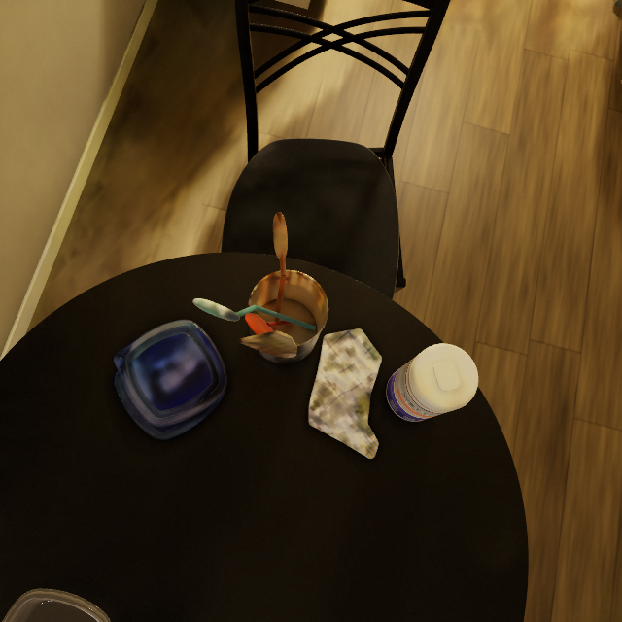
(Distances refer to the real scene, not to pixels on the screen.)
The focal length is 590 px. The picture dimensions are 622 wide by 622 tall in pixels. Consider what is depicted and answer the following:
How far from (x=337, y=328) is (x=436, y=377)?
0.28m

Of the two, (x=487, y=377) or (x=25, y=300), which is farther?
(x=487, y=377)

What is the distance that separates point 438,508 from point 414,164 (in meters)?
1.39

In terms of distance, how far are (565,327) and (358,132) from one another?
3.279ft

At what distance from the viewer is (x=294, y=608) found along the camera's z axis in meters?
1.01

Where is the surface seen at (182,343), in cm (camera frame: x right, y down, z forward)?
(-23.7, 6.0, 108.3)

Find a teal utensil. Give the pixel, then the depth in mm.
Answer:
[209, 305], 895 mm

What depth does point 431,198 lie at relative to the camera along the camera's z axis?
2.10 metres

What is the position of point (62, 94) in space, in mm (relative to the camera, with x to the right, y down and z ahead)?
(-713, -621, 1688)

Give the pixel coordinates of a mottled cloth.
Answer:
[342, 415]

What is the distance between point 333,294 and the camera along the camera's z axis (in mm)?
1163

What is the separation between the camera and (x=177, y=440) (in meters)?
1.06

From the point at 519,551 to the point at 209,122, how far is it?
1681 mm

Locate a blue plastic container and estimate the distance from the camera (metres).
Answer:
(182, 358), 1.075 metres

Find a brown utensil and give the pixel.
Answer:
(279, 344)

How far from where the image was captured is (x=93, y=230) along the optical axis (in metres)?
1.95

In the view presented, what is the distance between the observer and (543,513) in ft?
6.03

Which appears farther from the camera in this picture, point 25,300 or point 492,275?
point 492,275

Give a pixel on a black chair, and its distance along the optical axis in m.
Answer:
[319, 190], 1.522 m

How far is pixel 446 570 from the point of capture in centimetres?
104.5

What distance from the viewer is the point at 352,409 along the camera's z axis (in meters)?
1.09
